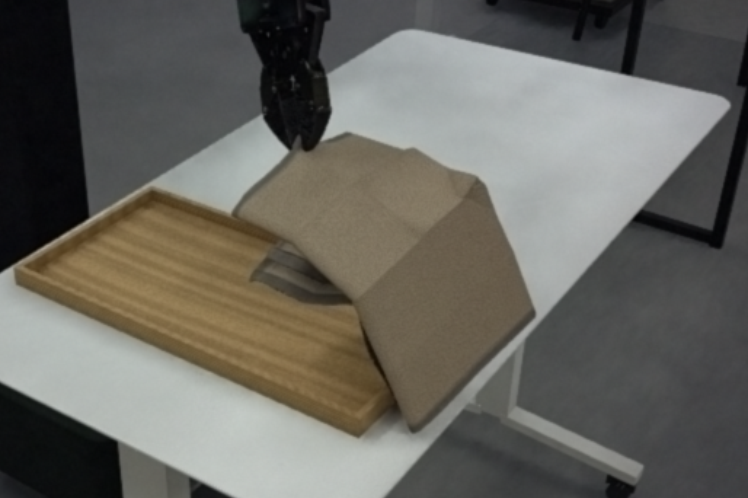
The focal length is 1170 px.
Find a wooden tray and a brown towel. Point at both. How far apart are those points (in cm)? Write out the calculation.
Wooden tray: pixel (370, 414), depth ≈ 118.9 cm
Brown towel: pixel (421, 332), depth ≈ 115.8 cm
Offset in the image plane ≈ 9.6 cm
Depth offset = 118.9 − 115.8 = 3.1 cm
Distance = √(offset in the image plane² + depth offset²) = √(9.6² + 3.1²) = 10.1 cm
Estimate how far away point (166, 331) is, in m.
1.310
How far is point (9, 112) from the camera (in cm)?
202.8
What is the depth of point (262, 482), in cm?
113.4
